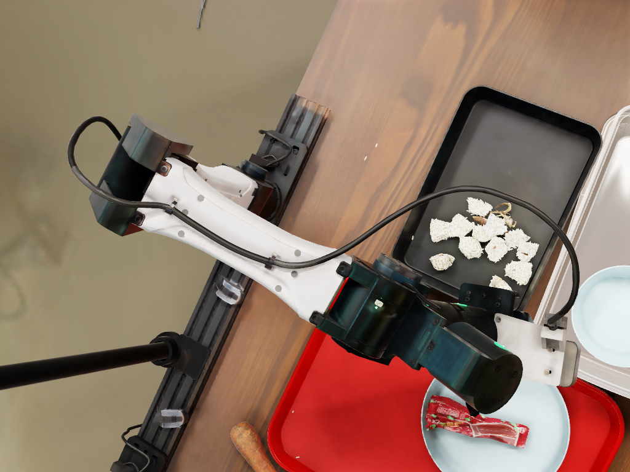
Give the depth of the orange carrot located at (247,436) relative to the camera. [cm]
102.3
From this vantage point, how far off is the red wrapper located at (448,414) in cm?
95.1
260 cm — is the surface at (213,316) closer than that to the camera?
Yes
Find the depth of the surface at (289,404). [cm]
103.2
